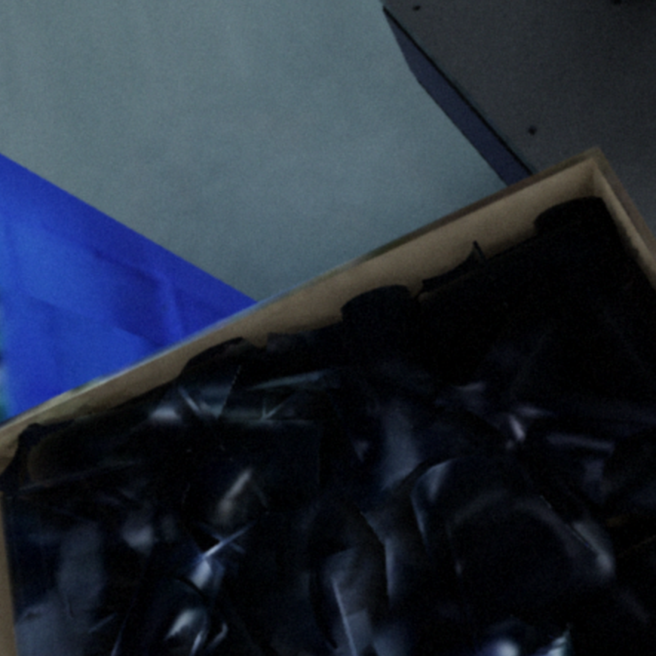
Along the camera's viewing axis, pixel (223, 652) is 21 centimeters out.
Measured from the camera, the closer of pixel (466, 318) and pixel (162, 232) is pixel (466, 318).
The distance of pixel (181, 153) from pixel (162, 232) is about 16 centimeters.
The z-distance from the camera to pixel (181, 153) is 131 centimeters.
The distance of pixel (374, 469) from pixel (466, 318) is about 5 centimeters.
